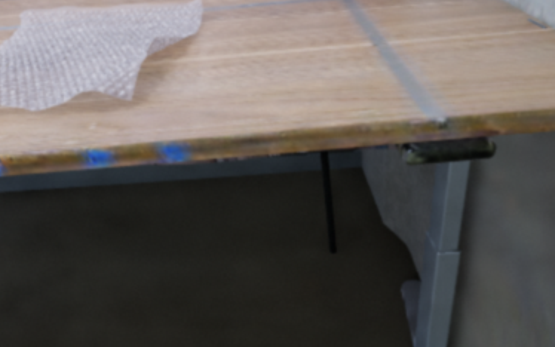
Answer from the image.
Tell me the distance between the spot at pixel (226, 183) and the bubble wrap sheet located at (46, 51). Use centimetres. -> My estimate is 131.5 cm.
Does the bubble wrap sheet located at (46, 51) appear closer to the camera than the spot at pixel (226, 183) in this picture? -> yes
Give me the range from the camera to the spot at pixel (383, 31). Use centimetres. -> The spot at pixel (383, 31) sits about 69.3 cm away.
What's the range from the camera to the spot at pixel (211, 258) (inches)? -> About 64.1 in.
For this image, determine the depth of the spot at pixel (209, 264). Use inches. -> 63.2 in.
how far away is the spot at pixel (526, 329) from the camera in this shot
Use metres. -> About 0.808 m from the camera.
